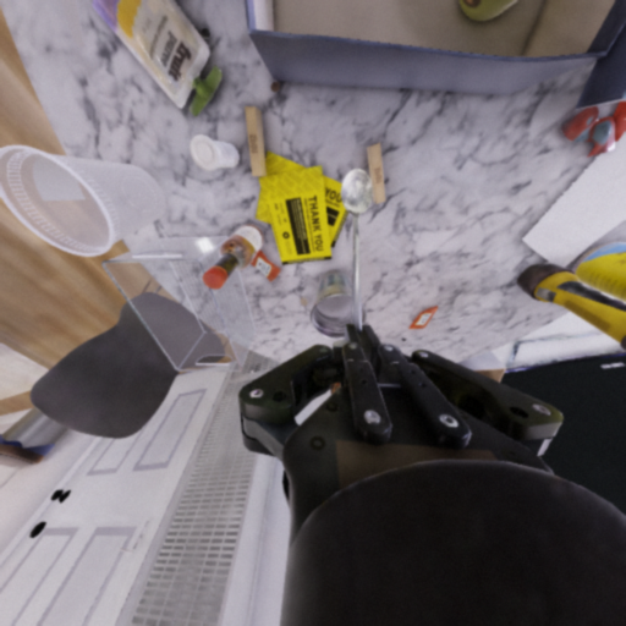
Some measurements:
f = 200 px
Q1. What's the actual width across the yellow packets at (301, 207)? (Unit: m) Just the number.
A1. 0.101

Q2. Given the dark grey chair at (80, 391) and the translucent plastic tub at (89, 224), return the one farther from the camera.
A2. dark grey chair

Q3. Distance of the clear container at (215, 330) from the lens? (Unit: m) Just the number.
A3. 0.537

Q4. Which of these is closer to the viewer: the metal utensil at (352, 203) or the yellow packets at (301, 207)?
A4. metal utensil

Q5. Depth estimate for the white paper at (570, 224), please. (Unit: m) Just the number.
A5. 0.351

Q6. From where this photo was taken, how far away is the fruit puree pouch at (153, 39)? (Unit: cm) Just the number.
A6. 23.5

